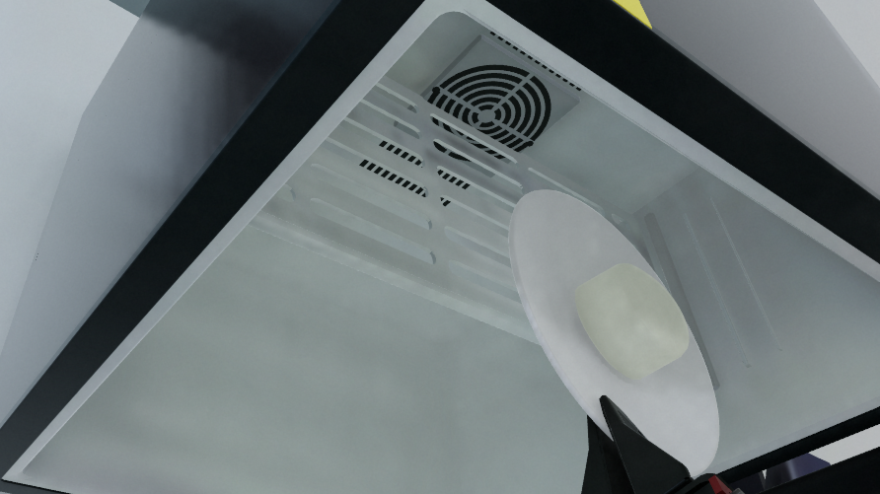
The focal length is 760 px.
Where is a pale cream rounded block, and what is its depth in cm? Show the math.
Location: (623, 319)
Opposite edges: (605, 271), (660, 367)
Apparent size = sqrt((660 - 605)^2 + (367 - 271)^2) = 111 px
True size: about 5.2 cm
Depth = focal length * true size / apparent size = 760 * 5.2 / 111 = 35.6 cm
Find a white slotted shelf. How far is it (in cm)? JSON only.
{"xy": [310, 234], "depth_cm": 37.9}
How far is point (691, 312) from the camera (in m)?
0.556
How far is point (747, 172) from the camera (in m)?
0.291
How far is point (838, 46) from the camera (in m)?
0.530
